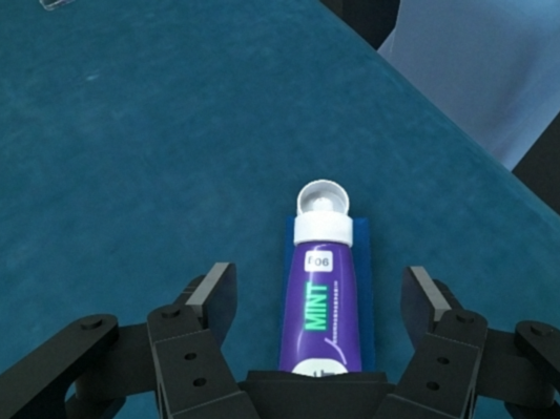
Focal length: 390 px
What is the forward (approach-axis) distance from the jaw tips to the purple toothpaste tube in cm?
Answer:
It's 4.1 cm.
Alignment to pixel (344, 200), two components please: lateral and vertical. Measure in cm.
Answer:
Translate 1.5 cm right and 1.3 cm up.
Are the gripper fingertips closer than 6 cm to pixel (355, 252)? (yes/no)
Answer:
No.
how far do I still have to push forward to be even with pixel (344, 200)
Measure in cm.
Answer:
Still 10.3 cm.
How much do the fingers need to go left or right to get in line with the purple toothpaste tube in cm?
Answer:
0.3 cm left or so.
